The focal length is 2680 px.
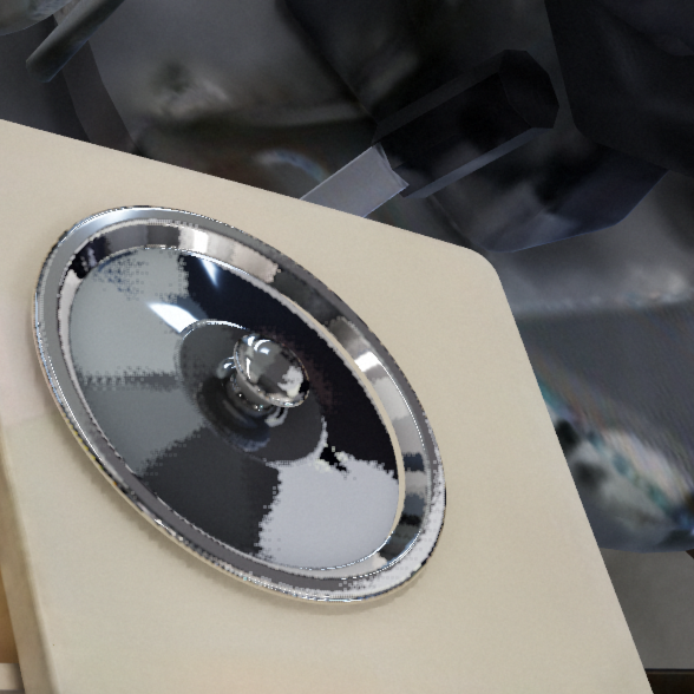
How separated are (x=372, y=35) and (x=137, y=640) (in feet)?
3.148

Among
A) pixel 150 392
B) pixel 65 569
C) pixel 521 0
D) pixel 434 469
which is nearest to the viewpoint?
pixel 65 569

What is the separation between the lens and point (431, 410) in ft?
1.888

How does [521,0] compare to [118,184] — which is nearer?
[118,184]

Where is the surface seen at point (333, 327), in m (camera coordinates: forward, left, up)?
(0.572, 0.003, 0.004)

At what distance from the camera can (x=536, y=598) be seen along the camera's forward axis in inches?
21.83

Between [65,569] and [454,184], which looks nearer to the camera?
[65,569]

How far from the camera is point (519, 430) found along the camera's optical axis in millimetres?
590

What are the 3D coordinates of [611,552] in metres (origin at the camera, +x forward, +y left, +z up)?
(2.086, -0.206, -0.160)

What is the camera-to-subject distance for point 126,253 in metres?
0.547

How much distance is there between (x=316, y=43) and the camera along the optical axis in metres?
1.444

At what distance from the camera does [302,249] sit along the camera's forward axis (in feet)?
1.920

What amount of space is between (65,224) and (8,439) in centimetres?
6.5

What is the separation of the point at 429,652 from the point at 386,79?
910mm

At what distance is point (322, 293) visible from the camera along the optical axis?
22.58 inches

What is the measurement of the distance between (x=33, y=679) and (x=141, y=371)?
0.257 feet

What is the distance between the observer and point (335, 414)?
550 millimetres
